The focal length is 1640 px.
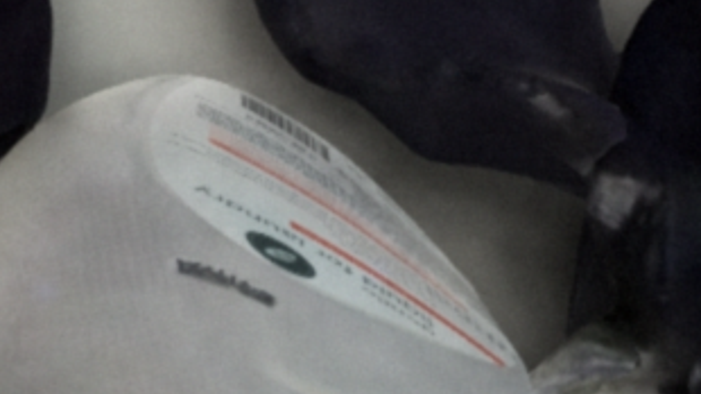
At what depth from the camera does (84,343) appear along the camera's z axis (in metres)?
0.30

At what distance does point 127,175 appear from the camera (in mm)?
350

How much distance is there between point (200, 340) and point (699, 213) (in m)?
0.16

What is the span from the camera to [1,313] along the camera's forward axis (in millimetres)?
312

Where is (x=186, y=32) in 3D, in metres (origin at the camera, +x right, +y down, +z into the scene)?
(-0.049, -0.049, 0.490)

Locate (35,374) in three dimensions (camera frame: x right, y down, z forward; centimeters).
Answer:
(-5.8, 3.3, 29.9)

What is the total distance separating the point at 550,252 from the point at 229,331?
23.3cm

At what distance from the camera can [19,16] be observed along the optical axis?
0.46 meters

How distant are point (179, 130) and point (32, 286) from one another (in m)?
0.09

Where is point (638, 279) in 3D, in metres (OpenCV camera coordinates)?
(0.074, 0.021, 0.427)

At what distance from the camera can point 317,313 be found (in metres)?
0.33

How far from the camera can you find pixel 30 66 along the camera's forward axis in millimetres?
459

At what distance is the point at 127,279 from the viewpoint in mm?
309

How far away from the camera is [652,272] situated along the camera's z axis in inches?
16.53

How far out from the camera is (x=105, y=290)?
30.7 centimetres
